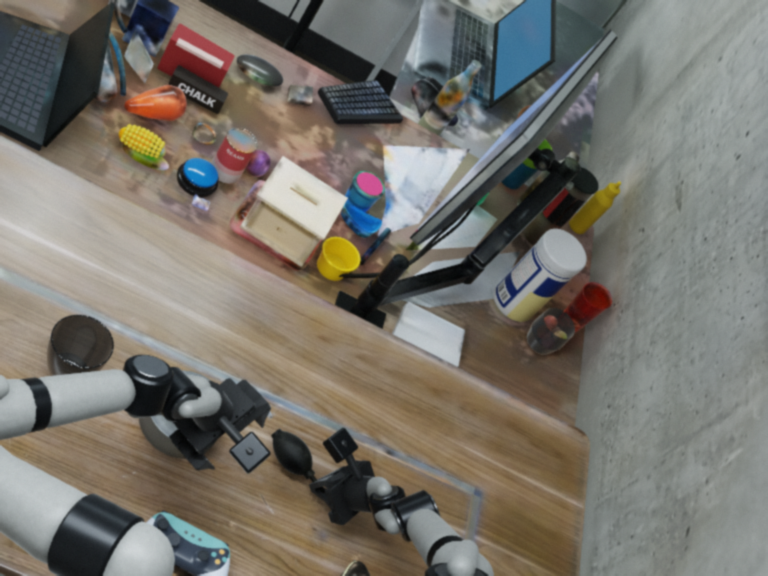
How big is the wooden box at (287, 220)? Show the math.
Physical size ≈ 16.2 cm
Edges: (271, 246), (315, 177)
Apparent size = sqrt((315 - 271)^2 + (246 - 177)^2) = 82 px
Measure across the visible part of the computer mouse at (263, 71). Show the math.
Physical size ≈ 11.4 cm
Edges: (237, 59), (282, 81)
Apparent size = sqrt((282 - 237)^2 + (81 - 59)^2) = 50 px
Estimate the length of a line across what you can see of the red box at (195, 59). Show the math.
Physical size ≈ 13.6 cm
Edges: (167, 45), (225, 74)
Apparent size = sqrt((225 - 167)^2 + (74 - 45)^2) = 65 px
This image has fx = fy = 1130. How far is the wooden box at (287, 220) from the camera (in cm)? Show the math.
Depth = focal length * physical size / apparent size = 1130 * 16.2 / 82 = 223.2 cm
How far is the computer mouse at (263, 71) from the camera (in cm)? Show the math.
Depth = focal length * physical size / apparent size = 1130 * 11.4 / 50 = 257.6 cm
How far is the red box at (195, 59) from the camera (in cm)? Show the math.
Depth = focal length * physical size / apparent size = 1130 * 13.6 / 65 = 236.4 cm
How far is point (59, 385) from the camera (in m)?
1.338
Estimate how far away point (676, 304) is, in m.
2.251
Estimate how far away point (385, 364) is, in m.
2.155
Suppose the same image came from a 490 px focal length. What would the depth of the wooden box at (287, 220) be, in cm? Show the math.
Depth = focal length * physical size / apparent size = 490 * 16.2 / 82 = 96.8 cm
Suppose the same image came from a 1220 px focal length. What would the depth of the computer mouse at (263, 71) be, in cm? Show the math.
Depth = focal length * physical size / apparent size = 1220 * 11.4 / 50 = 278.2 cm
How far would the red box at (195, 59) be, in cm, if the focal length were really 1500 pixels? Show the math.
Depth = focal length * physical size / apparent size = 1500 * 13.6 / 65 = 313.8 cm
